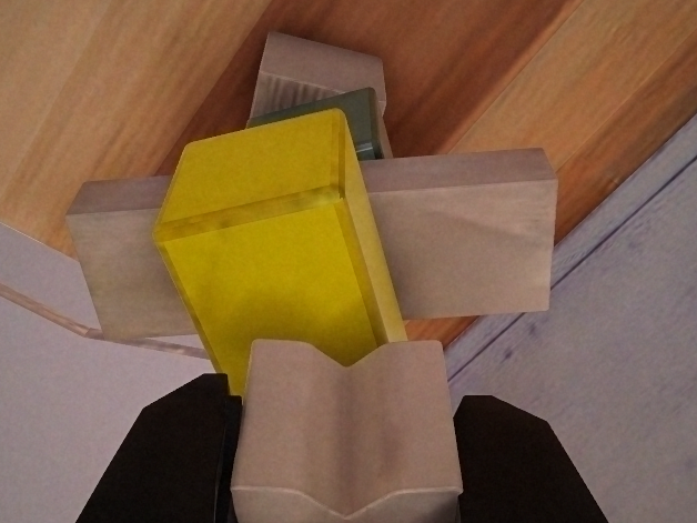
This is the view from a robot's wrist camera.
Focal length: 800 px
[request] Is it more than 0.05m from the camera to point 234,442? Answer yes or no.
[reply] Yes
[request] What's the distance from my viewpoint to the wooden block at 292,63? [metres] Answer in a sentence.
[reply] The range from the camera to the wooden block at 292,63 is 0.183m.
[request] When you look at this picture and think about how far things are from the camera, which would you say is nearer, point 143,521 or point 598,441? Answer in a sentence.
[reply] Of point 143,521 and point 598,441, the lower depth value goes to point 143,521.
